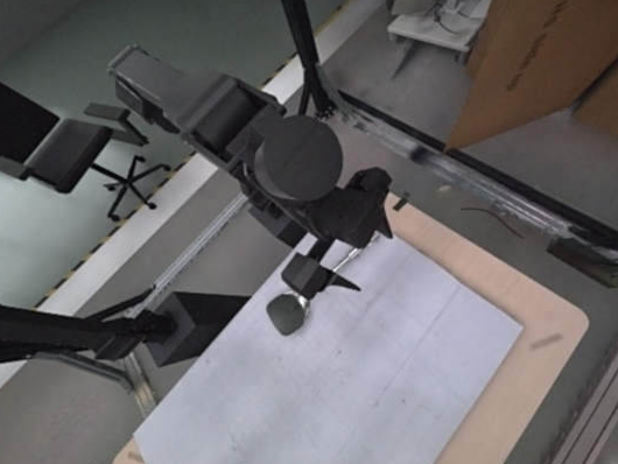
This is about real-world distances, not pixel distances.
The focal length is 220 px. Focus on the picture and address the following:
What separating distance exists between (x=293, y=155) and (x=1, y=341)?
1.73m

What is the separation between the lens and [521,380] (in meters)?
0.39

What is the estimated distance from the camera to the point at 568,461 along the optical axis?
69.8 centimetres

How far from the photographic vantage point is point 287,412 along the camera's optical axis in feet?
1.63

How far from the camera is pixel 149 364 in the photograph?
1.41 m

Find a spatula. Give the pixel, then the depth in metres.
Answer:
[288, 315], 0.542 metres

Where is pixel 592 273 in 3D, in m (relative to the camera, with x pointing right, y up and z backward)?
(1.225, -0.176, -0.811)

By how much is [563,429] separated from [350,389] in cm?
100.1

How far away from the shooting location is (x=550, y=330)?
1.312 feet

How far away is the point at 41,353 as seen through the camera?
122.0 cm

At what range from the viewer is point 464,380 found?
0.41 metres

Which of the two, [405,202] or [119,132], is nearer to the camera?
[405,202]

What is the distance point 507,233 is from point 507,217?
9.0 cm

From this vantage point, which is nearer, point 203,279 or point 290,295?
point 290,295

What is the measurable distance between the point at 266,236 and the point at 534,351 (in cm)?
127.9

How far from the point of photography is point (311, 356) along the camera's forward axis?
516mm

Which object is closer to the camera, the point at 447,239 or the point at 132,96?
the point at 132,96

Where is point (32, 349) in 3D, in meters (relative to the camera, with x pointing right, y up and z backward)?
(-1.282, -0.546, -1.182)
